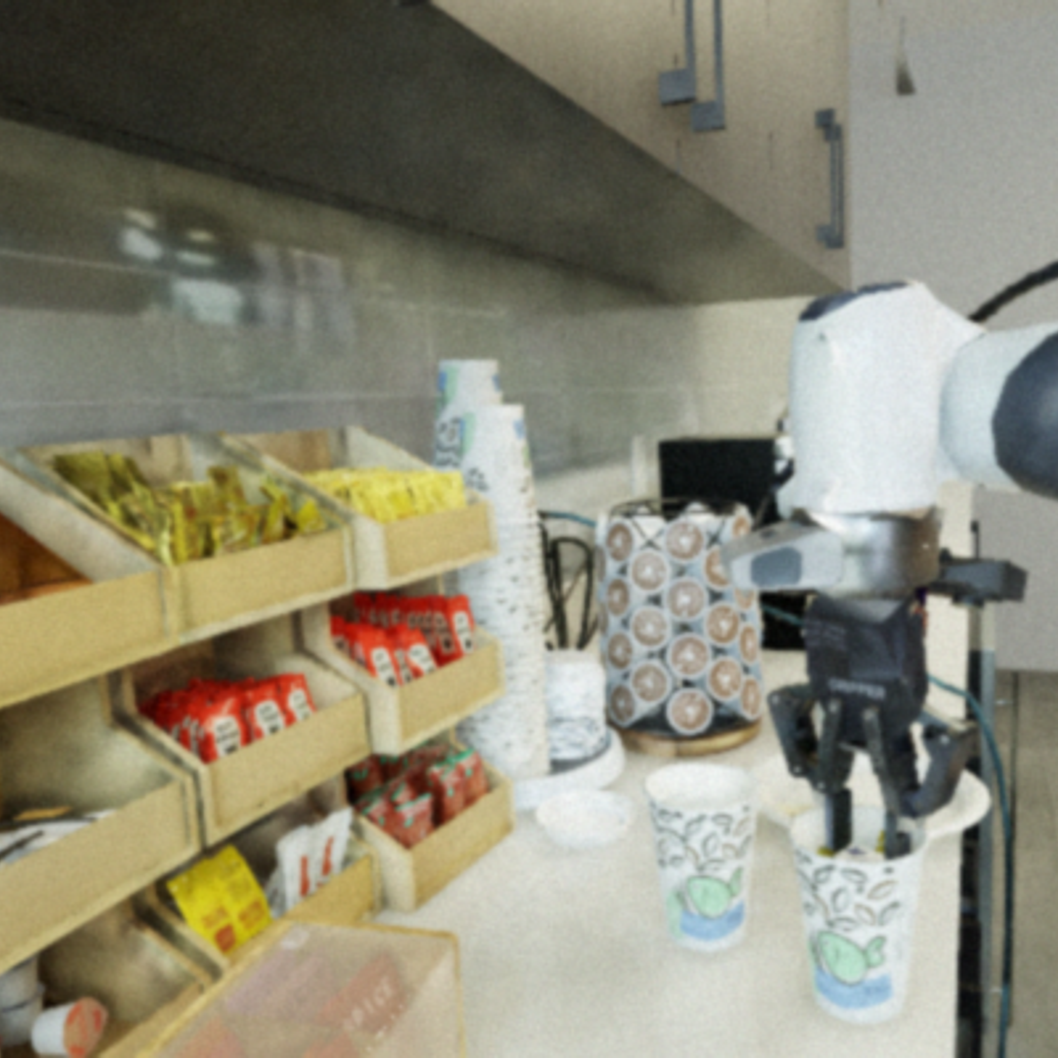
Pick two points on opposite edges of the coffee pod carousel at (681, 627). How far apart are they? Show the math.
Real span ≈ 17.0 cm
Opposite edges: (600, 633), (750, 622)
Apparent span = √((750 - 600)² + (633 - 622)²) = 150 px
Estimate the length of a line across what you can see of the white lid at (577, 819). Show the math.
Real span ≈ 9.0 cm
Opposite edges: (536, 819), (631, 819)
Apparent span = 631 - 536 = 95 px
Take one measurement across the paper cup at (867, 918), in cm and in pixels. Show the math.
Real span ≈ 7.0 cm
Opposite edges: (801, 908), (914, 926)
Apparent span = √((914 - 801)² + (926 - 908)²) = 114 px
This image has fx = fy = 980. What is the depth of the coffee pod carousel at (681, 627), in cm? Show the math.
Distance from the camera = focal length · real span / apparent span = 980 · 17.0 / 150 = 111.1 cm
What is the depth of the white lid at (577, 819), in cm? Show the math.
Distance from the camera = focal length · real span / apparent span = 980 · 9.0 / 95 = 92.8 cm
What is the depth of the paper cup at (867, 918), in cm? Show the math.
Distance from the camera = focal length · real span / apparent span = 980 · 7.0 / 114 = 60.2 cm
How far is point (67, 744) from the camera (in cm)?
62.0
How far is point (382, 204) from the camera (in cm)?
100.9
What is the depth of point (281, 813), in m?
0.80
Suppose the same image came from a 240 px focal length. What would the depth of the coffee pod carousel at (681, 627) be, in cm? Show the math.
Distance from the camera = focal length · real span / apparent span = 240 · 17.0 / 150 = 27.2 cm
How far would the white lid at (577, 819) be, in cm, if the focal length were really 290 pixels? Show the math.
Distance from the camera = focal length · real span / apparent span = 290 · 9.0 / 95 = 27.5 cm
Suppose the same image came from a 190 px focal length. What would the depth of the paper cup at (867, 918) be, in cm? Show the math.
Distance from the camera = focal length · real span / apparent span = 190 · 7.0 / 114 = 11.7 cm
